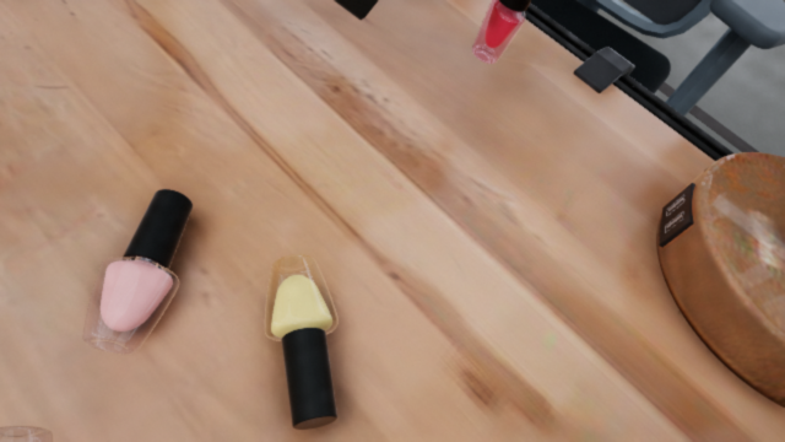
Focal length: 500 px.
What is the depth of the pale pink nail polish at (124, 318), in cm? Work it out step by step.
True span ≈ 3.3 cm
Edges: (113, 353), (145, 258)
Span in pixels = √((145 - 113)² + (353 - 258)²) = 100 px
Depth = focal length · true span / span in pixels = 500 · 3.3 / 100 = 16.5 cm
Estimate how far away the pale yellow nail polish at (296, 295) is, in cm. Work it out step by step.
True span ≈ 2.3 cm
Edges: (266, 300), (328, 291)
Span in pixels = √((328 - 266)² + (300 - 291)²) = 63 px
Depth = focal length · true span / span in pixels = 500 · 2.3 / 63 = 18.3 cm
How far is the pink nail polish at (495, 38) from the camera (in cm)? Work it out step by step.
True span ≈ 3.0 cm
Edges: (485, 62), (508, 8)
Span in pixels = √((508 - 485)² + (62 - 8)²) = 59 px
Depth = focal length · true span / span in pixels = 500 · 3.0 / 59 = 25.4 cm
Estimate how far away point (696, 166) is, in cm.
31.2
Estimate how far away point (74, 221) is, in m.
0.197
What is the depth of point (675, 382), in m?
0.221
